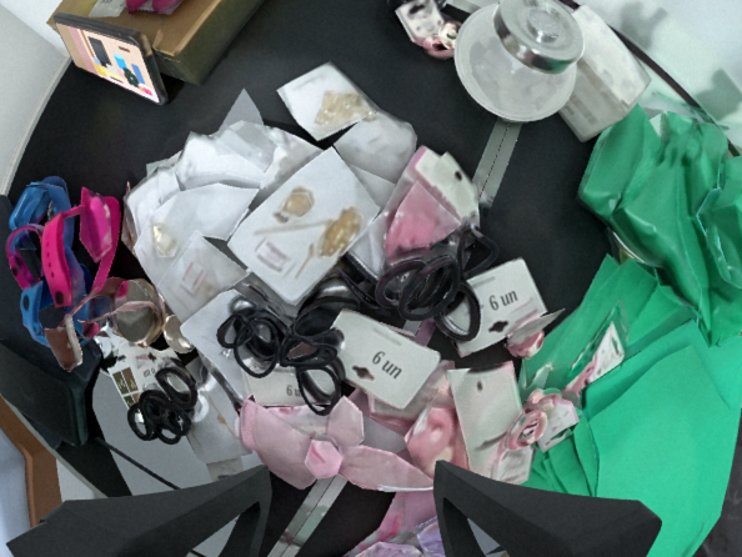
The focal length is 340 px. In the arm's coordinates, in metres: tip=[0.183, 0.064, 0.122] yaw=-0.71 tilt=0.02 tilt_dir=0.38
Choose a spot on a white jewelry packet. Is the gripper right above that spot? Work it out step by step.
White jewelry packet: pixel (310, 211)
Where the gripper would land: (354, 373)
Offset right in the picture: about -0.026 m
Offset up in the picture: about 0.107 m
Picture right, in the arm's axes = (cos(yaw), sin(yaw)) = (cos(-0.71), sin(-0.71)) = (0.758, -0.652)
Picture up, in the arm's axes = (-sin(yaw), cos(yaw)) = (0.652, 0.758)
Move = offset right * picture right + offset up * picture up = -0.026 * (0.758, -0.652) + 0.107 * (0.652, 0.758) = (0.050, 0.098) m
Goal = tip + move = (0.183, 0.064) + (0.050, 0.098) = (0.233, 0.162) m
Length of the move = sqrt(0.050^2 + 0.098^2) = 0.110 m
Lined up (within 0.02 m)? 0.110 >= 0.02, so no
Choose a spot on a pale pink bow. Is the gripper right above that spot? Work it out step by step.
Pale pink bow: pixel (360, 452)
Where the gripper would land: (354, 373)
Offset right in the picture: about 0.003 m
Offset up in the picture: about -0.039 m
Picture right, in the arm's axes = (cos(yaw), sin(yaw)) = (cos(-0.71), sin(-0.71)) = (0.758, -0.652)
Picture up, in the arm's axes = (-sin(yaw), cos(yaw)) = (0.652, 0.758)
Move = offset right * picture right + offset up * picture up = 0.003 * (0.758, -0.652) + (-0.039) * (0.652, 0.758) = (-0.023, -0.032) m
Goal = tip + move = (0.183, 0.064) + (-0.023, -0.032) = (0.160, 0.032) m
Length of the move = sqrt((-0.023)^2 + (-0.032)^2) = 0.039 m
Lined up (within 0.02 m)? 0.039 >= 0.02, so no
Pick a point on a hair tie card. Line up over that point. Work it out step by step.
Hair tie card: pixel (401, 376)
Where the gripper would land: (354, 373)
Offset right in the picture: about 0.027 m
Offset up in the picture: about 0.011 m
Picture right, in the arm's axes = (cos(yaw), sin(yaw)) = (cos(-0.71), sin(-0.71)) = (0.758, -0.652)
Picture up, in the arm's axes = (-sin(yaw), cos(yaw)) = (0.652, 0.758)
Move = offset right * picture right + offset up * picture up = 0.027 * (0.758, -0.652) + 0.011 * (0.652, 0.758) = (0.028, -0.009) m
Goal = tip + move = (0.183, 0.064) + (0.028, -0.009) = (0.211, 0.055) m
Length of the move = sqrt(0.028^2 + (-0.009)^2) = 0.029 m
Lined up before the move (within 0.02 m)? 0.029 >= 0.02, so no
